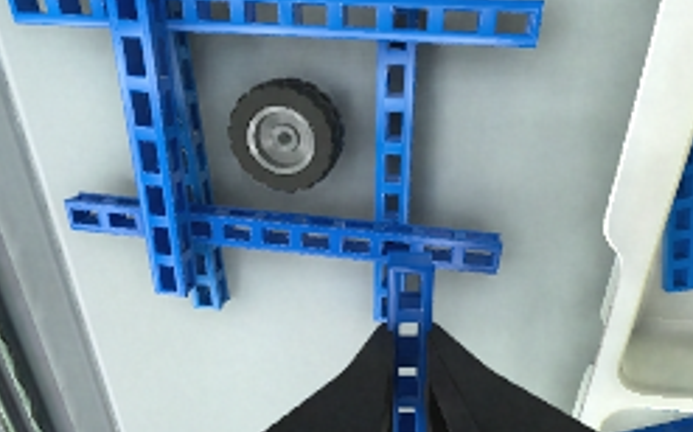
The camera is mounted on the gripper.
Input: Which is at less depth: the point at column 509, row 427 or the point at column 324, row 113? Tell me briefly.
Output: The point at column 509, row 427 sits closer.
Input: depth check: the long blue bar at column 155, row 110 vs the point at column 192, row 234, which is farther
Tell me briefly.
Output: It would be the point at column 192, row 234.
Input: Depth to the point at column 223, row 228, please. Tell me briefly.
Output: Roughly 13.5 cm.
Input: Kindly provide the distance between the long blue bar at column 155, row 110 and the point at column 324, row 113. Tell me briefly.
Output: Just about 4.0 cm.
